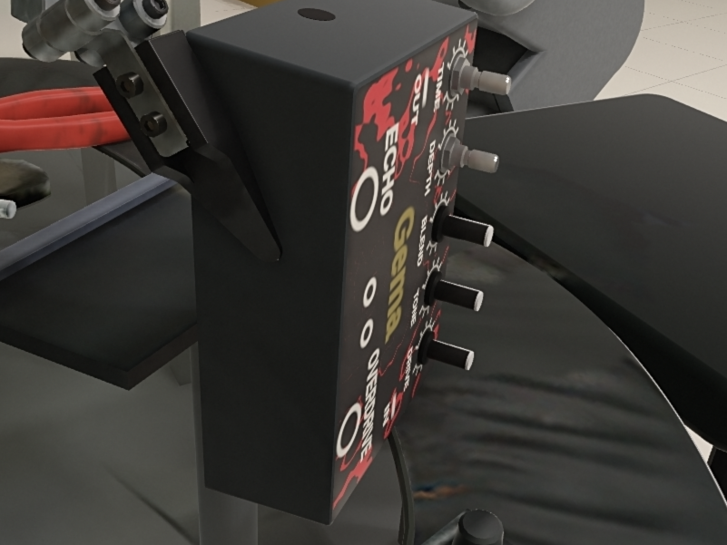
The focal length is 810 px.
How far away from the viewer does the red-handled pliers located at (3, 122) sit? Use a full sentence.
The red-handled pliers located at (3, 122) lie at roughly 44.8 cm from the camera.

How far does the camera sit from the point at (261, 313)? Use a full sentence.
Looking through the camera, the point at (261, 313) is about 22.3 cm away.

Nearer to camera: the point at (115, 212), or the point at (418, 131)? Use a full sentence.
Of the point at (115, 212) and the point at (418, 131), the camera is closer to the point at (418, 131).

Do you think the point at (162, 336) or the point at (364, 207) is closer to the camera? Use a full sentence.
Of the point at (162, 336) and the point at (364, 207), the lower depth value goes to the point at (364, 207).

